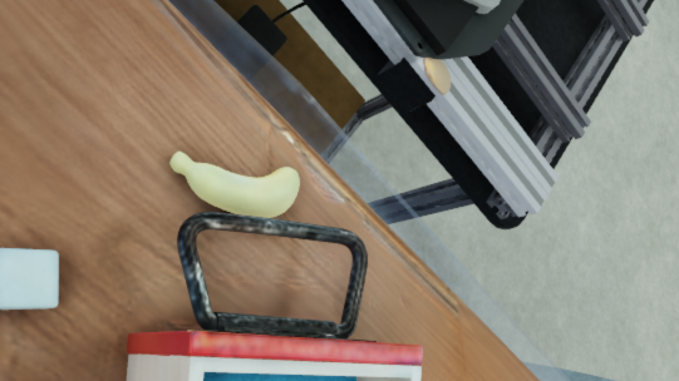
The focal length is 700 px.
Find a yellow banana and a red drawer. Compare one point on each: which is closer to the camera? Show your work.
Yellow banana: pixel (269, 192), depth ≈ 35.8 cm
Red drawer: pixel (235, 339), depth ≈ 27.5 cm
Comparison: 27.5 < 35.8
Closer: red drawer
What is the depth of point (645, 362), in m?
1.677
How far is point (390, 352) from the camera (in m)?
0.319
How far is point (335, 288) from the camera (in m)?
0.403
